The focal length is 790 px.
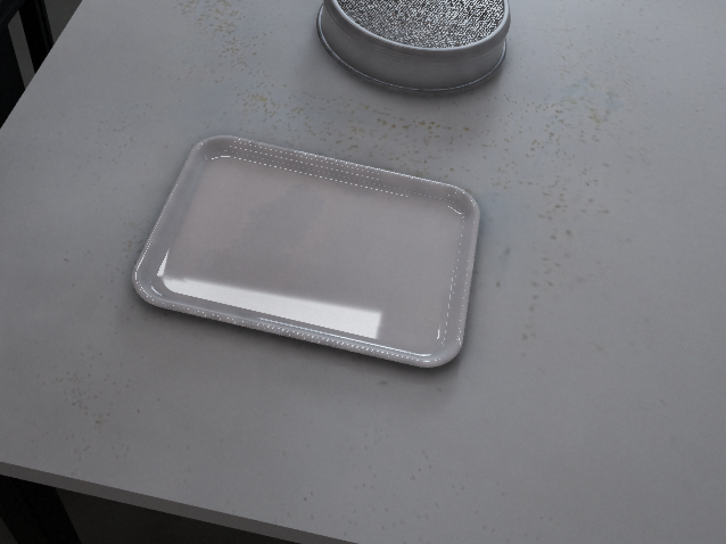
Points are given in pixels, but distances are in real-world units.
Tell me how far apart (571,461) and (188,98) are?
47.7 cm

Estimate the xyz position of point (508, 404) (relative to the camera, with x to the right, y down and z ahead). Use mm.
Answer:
(109, 99, 592)

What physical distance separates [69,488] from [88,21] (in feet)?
1.627

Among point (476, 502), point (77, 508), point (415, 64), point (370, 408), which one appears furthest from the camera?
point (77, 508)

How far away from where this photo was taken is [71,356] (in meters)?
0.574

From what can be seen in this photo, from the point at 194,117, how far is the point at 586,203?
37.5cm

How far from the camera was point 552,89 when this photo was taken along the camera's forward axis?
0.832m

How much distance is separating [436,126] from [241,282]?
269mm

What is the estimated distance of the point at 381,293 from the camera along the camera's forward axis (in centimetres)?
63.8

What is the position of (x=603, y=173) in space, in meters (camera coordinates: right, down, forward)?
(0.232, -0.095, 0.761)

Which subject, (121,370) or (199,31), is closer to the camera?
(121,370)

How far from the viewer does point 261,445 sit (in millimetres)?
549

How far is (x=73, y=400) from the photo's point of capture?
1.815ft

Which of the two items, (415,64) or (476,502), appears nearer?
(476,502)

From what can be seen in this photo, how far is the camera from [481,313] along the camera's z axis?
0.641 metres

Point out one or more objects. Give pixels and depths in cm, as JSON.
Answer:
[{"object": "white tray", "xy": [361, 255], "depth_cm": 65.9}, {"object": "silver metal sieve", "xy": [469, 69], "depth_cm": 79.8}]

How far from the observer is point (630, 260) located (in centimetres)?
69.6

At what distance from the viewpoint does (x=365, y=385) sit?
0.588m
